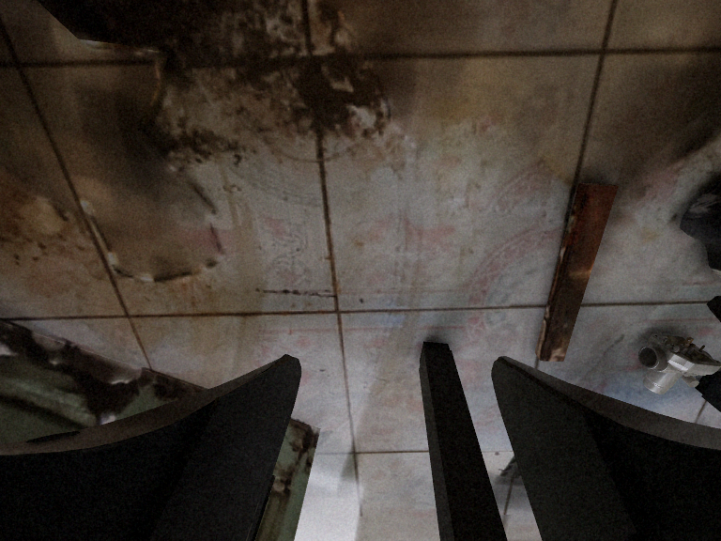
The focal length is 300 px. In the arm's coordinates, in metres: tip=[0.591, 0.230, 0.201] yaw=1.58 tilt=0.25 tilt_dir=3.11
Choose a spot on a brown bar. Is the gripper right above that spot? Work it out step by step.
Brown bar: pixel (556, 313)
Where the gripper would land: (391, 210)
Gap right in the image ≈ 0.223 m
Gap up in the image ≈ -0.136 m
Image right, in the arm's axes = (cos(yaw), sin(yaw)) = (cos(1.58), sin(1.58)) = (-0.009, 1.000)
Image up, in the arm's axes = (-sin(yaw), cos(yaw)) = (-1.000, -0.009)
Move = gap right × image right + gap up × image up = 0.223 × (-0.009, 1.000) + (-0.136) × (-1.000, -0.009) = (0.134, 0.224) m
Target = tip + move = (0.591, 0.230) + (0.134, 0.224) = (0.725, 0.454) m
Distance to move = √(0.134² + 0.224²) = 0.261 m
Lined up (within 0.02 m)? 0.261 ≥ 0.02, so no
